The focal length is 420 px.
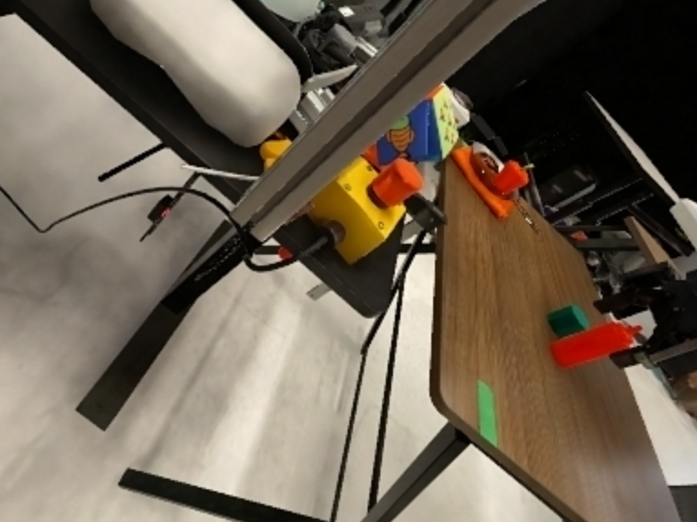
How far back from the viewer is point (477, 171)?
78.3cm

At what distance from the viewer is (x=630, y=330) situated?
627mm

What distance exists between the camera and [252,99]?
0.325 metres

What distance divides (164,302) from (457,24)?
915 mm

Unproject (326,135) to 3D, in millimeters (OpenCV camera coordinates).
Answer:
(-20, -94, 280)

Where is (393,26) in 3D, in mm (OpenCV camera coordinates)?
(82, -501, 801)

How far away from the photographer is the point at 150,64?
354 mm

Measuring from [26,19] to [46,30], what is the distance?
2.1 centimetres

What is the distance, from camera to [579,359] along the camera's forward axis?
65.5 centimetres

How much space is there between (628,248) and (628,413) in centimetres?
42.2

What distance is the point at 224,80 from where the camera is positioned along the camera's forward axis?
303 mm

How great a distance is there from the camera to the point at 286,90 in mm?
348

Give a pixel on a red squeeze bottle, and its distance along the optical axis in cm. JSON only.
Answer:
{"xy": [572, 350], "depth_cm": 65.6}

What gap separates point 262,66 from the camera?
318 millimetres
